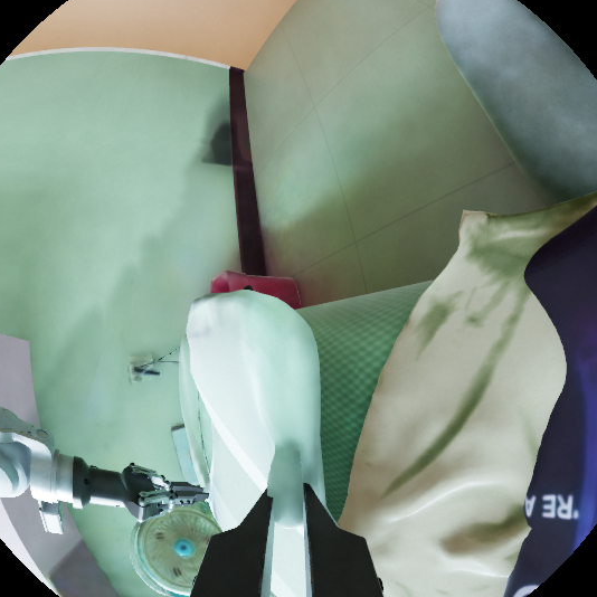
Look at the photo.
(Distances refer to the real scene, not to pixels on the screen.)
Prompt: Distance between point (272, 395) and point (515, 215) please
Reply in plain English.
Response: The direct distance between point (272, 395) and point (515, 215) works out to 12.4 cm.

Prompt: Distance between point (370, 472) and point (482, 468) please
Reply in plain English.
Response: The direct distance between point (370, 472) and point (482, 468) works out to 7.5 cm.

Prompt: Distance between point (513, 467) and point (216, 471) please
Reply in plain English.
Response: The direct distance between point (513, 467) and point (216, 471) works out to 33.5 cm.

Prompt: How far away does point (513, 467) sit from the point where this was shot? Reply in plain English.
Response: The depth of point (513, 467) is 6.3 cm.

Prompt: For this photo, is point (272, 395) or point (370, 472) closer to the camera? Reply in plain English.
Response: Of point (272, 395) and point (370, 472), the camera is closer to point (272, 395).

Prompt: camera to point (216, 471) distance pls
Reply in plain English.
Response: The image puts point (216, 471) at a depth of 28.0 cm.

